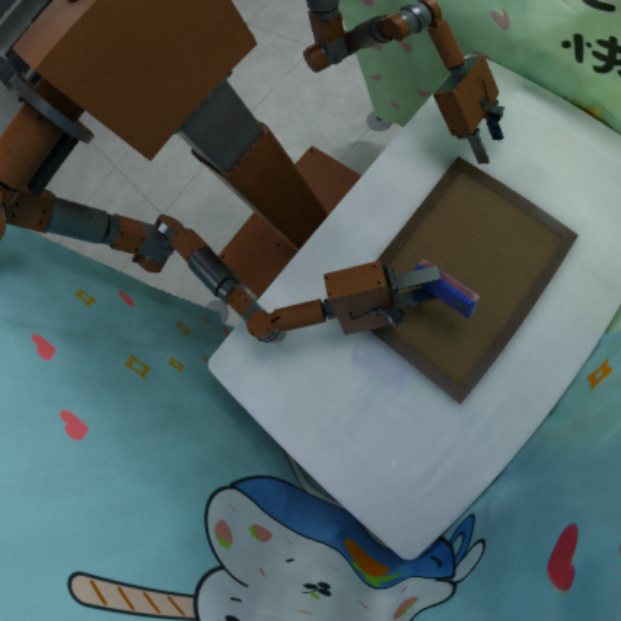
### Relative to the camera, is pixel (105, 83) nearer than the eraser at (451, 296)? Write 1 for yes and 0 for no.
1

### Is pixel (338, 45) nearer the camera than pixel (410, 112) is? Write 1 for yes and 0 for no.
1

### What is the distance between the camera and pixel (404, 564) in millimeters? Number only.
688

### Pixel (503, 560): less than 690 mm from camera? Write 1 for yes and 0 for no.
1

